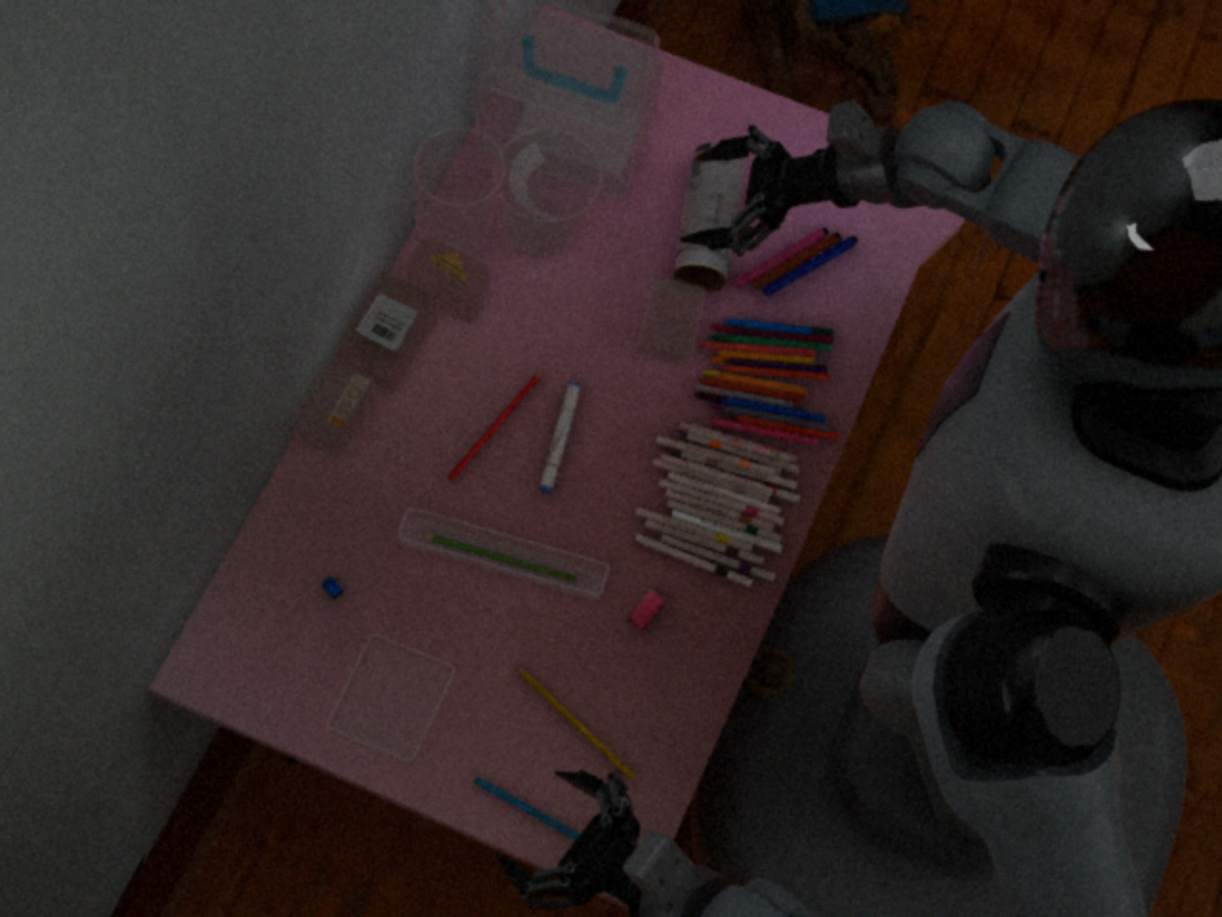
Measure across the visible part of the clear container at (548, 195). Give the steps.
Real size ≈ 14.8 cm
Opposite edges: (542, 257), (556, 128)
Size in the image = √((556 − 542)² + (257 − 128)²) = 130 px
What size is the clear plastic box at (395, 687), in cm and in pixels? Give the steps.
Real size ≈ 11.1 cm
Opposite edges: (368, 750), (413, 649)
Size in the image = √((413 − 368)² + (750 − 649)²) = 111 px
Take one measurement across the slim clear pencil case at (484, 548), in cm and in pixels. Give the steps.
Real size ≈ 22.6 cm
Opposite edges: (401, 524), (604, 583)
Size in the image = √((604 − 401)² + (583 − 524)²) = 211 px
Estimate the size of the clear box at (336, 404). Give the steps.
Real size ≈ 10.1 cm
Opposite edges: (311, 450), (357, 368)
Size in the image = √((357 − 311)² + (450 − 368)²) = 94 px
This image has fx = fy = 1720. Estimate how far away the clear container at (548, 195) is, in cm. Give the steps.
Depth = focal length × real size ÷ size in the image = 1720 × 14.8 ÷ 130 = 195.8 cm
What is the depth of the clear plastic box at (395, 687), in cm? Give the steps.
Depth = focal length × real size ÷ size in the image = 1720 × 11.1 ÷ 111 = 172.0 cm
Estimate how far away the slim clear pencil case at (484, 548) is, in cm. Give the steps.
Depth = focal length × real size ÷ size in the image = 1720 × 22.6 ÷ 211 = 184.2 cm
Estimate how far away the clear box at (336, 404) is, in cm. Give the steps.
Depth = focal length × real size ÷ size in the image = 1720 × 10.1 ÷ 94 = 184.8 cm
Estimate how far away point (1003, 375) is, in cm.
115.6
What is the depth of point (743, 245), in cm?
177.8
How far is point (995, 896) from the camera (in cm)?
196.2
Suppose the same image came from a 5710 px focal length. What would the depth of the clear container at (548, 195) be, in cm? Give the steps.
Depth = focal length × real size ÷ size in the image = 5710 × 14.8 ÷ 130 = 650.1 cm
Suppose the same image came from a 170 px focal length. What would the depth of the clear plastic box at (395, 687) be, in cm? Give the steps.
Depth = focal length × real size ÷ size in the image = 170 × 11.1 ÷ 111 = 17.0 cm
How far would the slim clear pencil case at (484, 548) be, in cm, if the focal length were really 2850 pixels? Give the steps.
Depth = focal length × real size ÷ size in the image = 2850 × 22.6 ÷ 211 = 305.3 cm
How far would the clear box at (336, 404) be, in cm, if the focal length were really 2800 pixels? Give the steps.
Depth = focal length × real size ÷ size in the image = 2800 × 10.1 ÷ 94 = 300.9 cm
